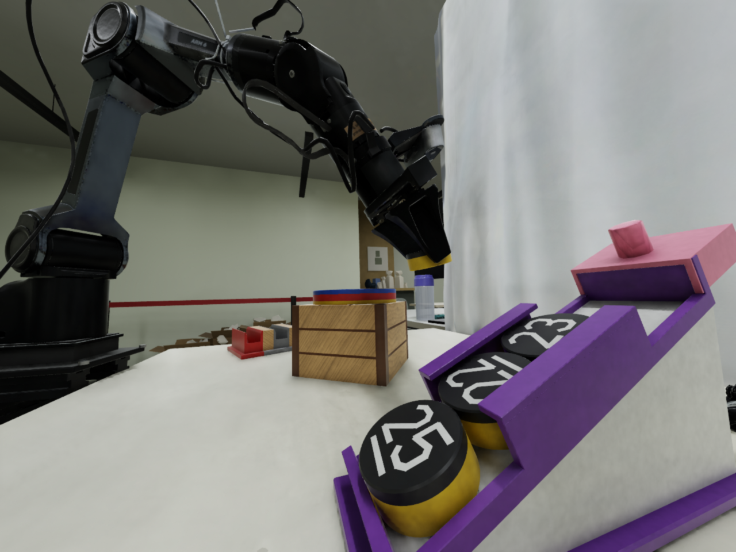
quick q: the big tin at (340, 298) farther from cam than the rack at (268, 342)? True or false?
False.
Who's farther from the camera here, the small tin at (436, 470) or the crate at (378, 352)?
The crate.
Report the depth value at the spot at pixel (130, 117). Report lengths in meters.
~0.343 meters.
Between the crate at (378, 352) and the big tin at (340, 298), what's the distance? Report lengths in meters.
~0.083 meters.
The spot at pixel (46, 451) and the jar at (427, 308): which of them is farther from the lens?
The jar at (427, 308).
Depth reading at the spot at pixel (279, 48)? Report lengths in meters.
~0.241 meters.
For this image, is the spot at pixel (193, 87) less than 0.2 meters away from the camera? True or false?
False.
How far off is the spot at pixel (509, 107) from whoever took this picture? Report lengths in meters.
~0.521 meters.
